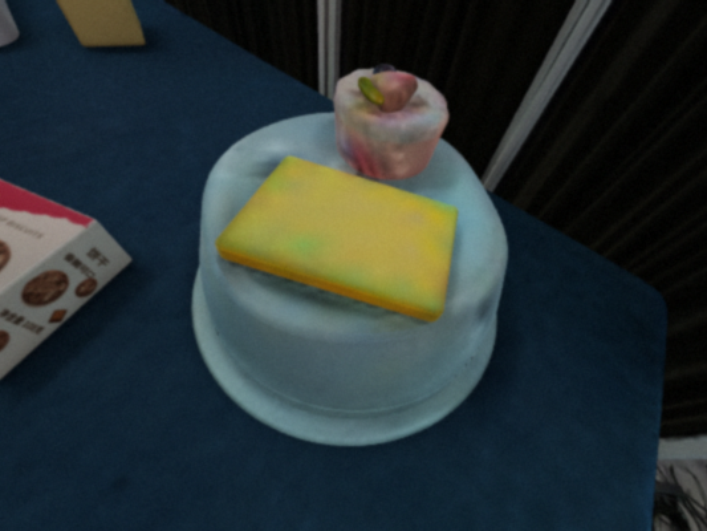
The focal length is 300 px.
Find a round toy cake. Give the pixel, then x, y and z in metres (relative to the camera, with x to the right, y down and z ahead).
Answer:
[387,112], at (0.019, -0.082, 0.159)

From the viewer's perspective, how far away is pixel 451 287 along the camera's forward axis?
0.481 ft

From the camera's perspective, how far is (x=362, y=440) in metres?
0.192

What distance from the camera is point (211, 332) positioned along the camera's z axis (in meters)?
0.222

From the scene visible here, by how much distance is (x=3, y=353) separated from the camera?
197 millimetres

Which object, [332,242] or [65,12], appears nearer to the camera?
[332,242]

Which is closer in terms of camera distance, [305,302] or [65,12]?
[305,302]

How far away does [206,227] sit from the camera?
159 mm

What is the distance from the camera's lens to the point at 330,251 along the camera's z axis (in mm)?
138

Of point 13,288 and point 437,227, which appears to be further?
point 13,288

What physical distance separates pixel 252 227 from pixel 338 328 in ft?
0.199

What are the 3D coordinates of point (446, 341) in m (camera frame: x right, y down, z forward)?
(0.049, 0.039, 0.150)

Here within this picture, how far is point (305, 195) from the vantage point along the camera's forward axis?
6.14 inches

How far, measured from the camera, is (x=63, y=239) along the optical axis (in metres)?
0.204

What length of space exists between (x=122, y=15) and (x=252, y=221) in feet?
1.552

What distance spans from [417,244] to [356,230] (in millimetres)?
31

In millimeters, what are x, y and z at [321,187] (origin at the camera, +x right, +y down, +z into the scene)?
(-16, -41, 160)

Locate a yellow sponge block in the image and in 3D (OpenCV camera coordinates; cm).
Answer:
(358, 246), at (0.3, -0.9, 14.1)

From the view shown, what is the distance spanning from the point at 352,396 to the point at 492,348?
0.134 meters
